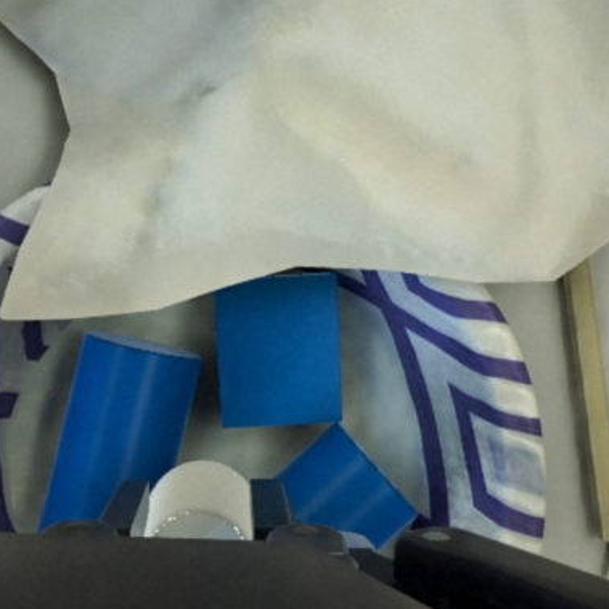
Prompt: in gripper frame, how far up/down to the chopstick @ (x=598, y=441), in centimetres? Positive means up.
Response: 1.1

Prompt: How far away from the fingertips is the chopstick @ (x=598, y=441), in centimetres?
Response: 11.1

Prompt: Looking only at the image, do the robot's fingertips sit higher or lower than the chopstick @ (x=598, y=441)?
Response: lower

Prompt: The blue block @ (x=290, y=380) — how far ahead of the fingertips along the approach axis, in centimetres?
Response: 3.4

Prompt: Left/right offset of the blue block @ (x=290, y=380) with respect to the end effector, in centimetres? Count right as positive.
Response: 2.0

